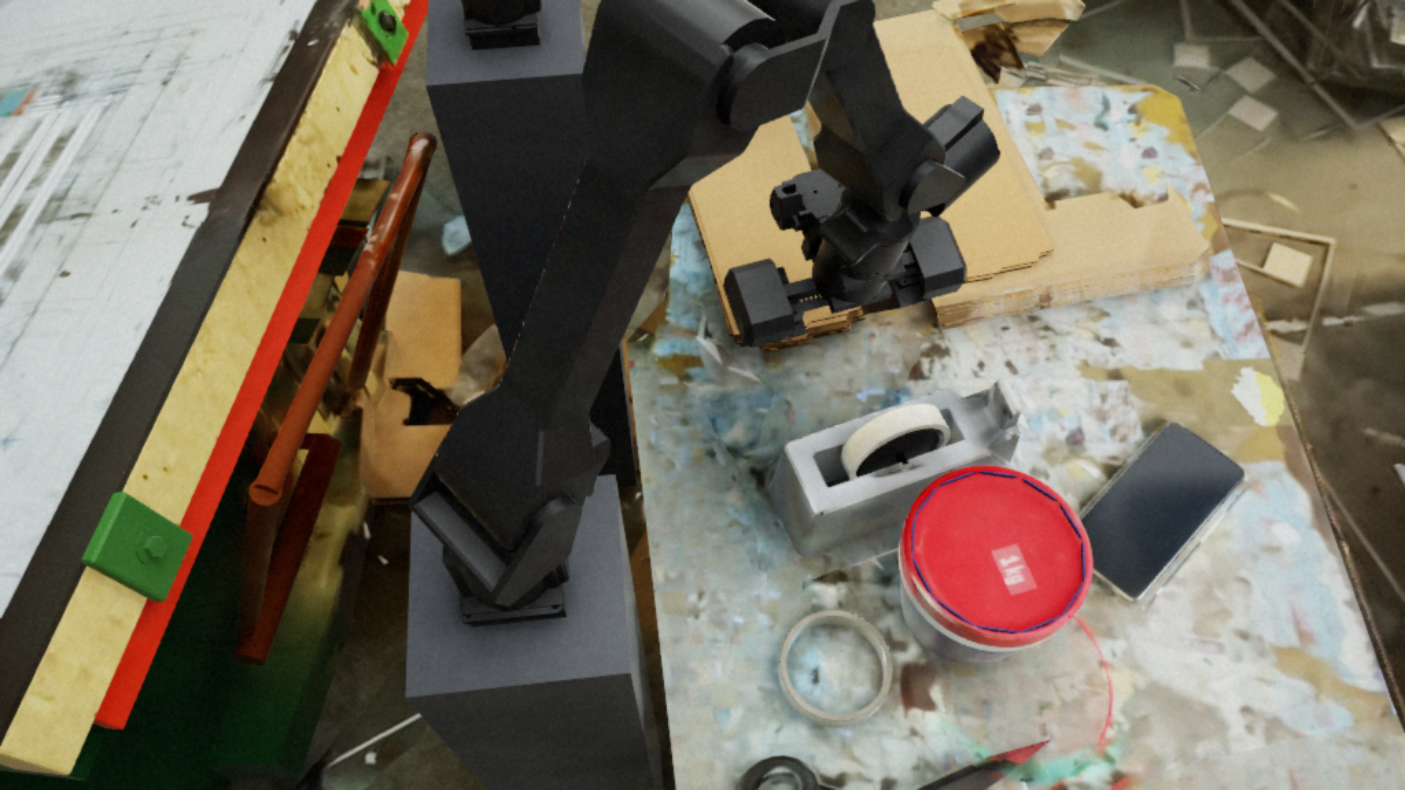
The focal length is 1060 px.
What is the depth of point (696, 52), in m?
0.430
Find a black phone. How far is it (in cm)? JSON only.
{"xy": [1151, 491], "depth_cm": 88.7}
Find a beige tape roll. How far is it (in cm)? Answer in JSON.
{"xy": [825, 720], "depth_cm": 78.2}
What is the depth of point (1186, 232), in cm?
99.6
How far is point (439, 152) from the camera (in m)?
2.049
